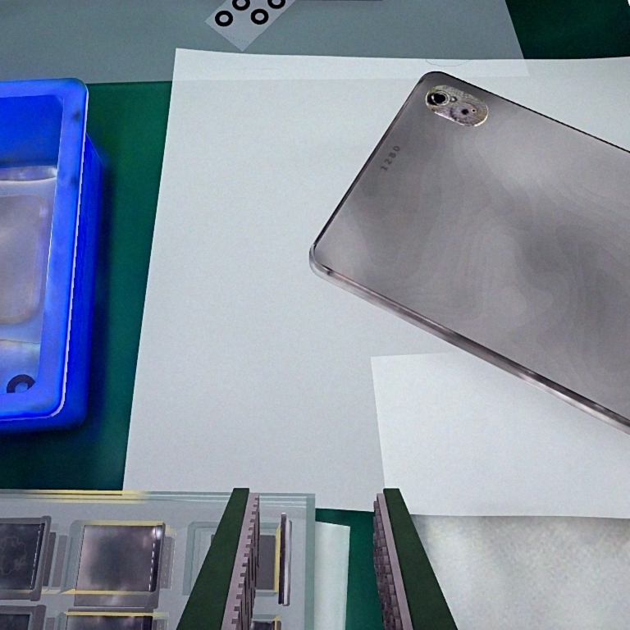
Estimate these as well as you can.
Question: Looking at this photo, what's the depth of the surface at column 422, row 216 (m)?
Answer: About 0.305 metres.

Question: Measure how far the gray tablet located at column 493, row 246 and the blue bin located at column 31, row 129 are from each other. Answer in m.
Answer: About 0.217 metres.

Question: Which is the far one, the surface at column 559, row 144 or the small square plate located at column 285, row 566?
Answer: The surface at column 559, row 144.

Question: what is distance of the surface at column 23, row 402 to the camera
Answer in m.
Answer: About 0.236 metres.

